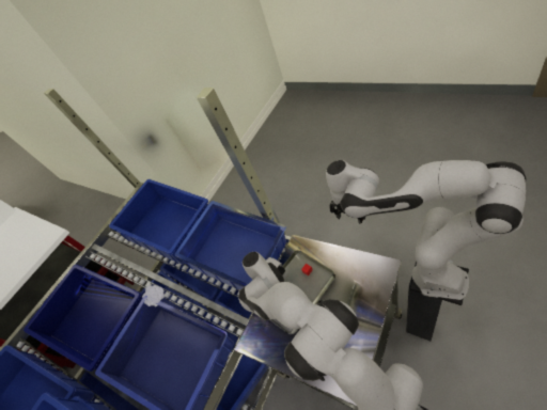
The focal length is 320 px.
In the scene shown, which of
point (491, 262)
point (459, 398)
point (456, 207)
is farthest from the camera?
point (456, 207)

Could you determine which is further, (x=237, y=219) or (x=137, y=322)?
(x=237, y=219)

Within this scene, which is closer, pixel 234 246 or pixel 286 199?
pixel 234 246

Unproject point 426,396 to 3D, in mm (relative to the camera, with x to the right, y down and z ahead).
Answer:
(836, 1046, 1744)

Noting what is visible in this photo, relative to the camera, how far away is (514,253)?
2054 mm

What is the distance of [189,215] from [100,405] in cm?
102.2

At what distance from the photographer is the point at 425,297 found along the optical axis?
1.459 meters

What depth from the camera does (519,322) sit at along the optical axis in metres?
1.822

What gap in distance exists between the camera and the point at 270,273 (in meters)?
1.167

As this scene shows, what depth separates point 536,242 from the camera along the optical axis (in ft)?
6.737

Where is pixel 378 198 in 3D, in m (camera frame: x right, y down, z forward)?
(0.328, -0.022, 0.998)

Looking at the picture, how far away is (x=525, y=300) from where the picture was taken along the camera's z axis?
1.881m

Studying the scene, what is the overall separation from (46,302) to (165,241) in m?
0.634

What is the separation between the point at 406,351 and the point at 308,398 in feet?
2.125

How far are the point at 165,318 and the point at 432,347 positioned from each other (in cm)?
152.3

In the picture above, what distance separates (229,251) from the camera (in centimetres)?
177.6

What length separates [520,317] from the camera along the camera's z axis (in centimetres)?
183.6
